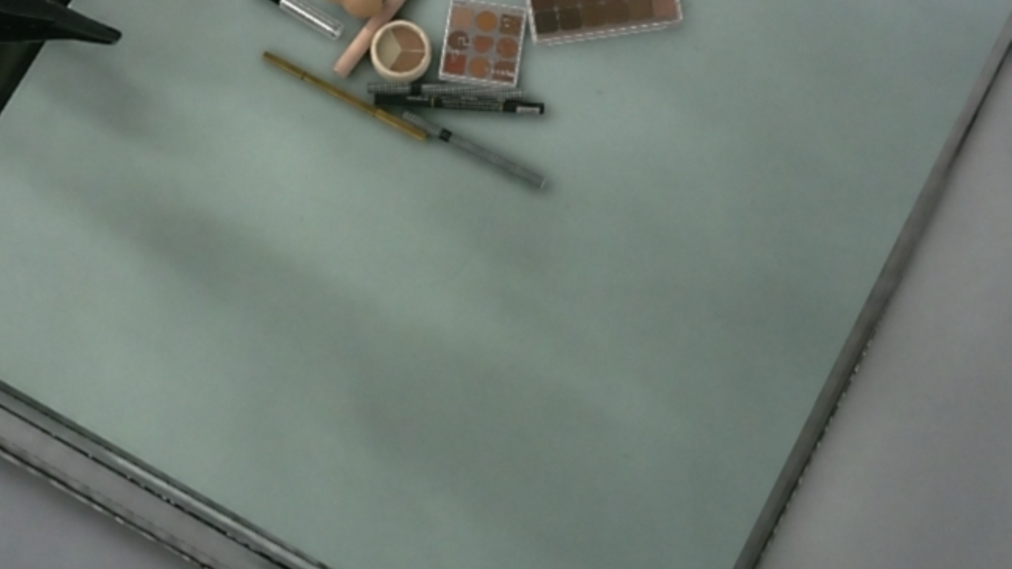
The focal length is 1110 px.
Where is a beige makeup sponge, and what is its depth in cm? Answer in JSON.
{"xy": [368, 0], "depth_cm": 91.1}
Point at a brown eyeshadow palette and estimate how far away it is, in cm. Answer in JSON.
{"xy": [573, 8], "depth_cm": 92.9}
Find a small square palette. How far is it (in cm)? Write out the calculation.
Location: (474, 42)
Endpoints: (476, 84), (489, 1)
Apparent span = √((489 − 476)² + (84 − 1)²) = 84 px
Actual span ≈ 7.2 cm
Distance = focal length × actual span ÷ apparent span = 1110 × 7.2 ÷ 84 = 95.1 cm
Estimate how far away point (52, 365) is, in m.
0.900
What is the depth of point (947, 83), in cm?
93.5
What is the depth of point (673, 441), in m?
0.894
